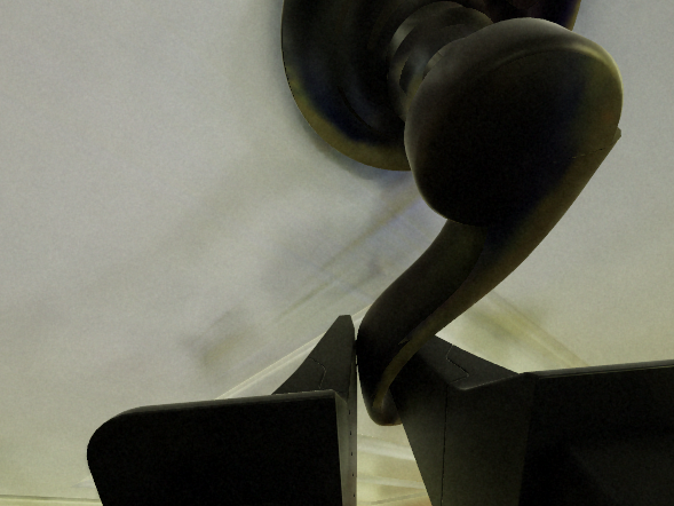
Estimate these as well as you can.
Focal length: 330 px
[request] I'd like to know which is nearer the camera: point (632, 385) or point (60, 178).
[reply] point (632, 385)
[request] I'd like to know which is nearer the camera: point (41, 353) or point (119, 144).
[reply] point (119, 144)
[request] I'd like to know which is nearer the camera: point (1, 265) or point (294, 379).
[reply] point (294, 379)
